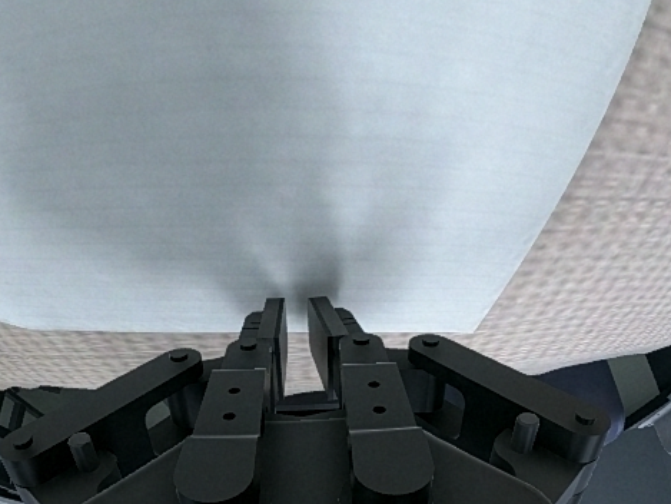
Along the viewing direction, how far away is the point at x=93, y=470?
It's about 68 mm away.
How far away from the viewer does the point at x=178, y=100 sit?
90 mm.
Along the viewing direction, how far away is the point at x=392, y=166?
112 mm from the camera.
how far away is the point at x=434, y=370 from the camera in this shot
Its depth is about 102 mm.
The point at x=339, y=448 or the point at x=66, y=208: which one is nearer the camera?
The point at x=339, y=448, I think.
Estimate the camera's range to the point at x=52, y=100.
Close to 83 mm.
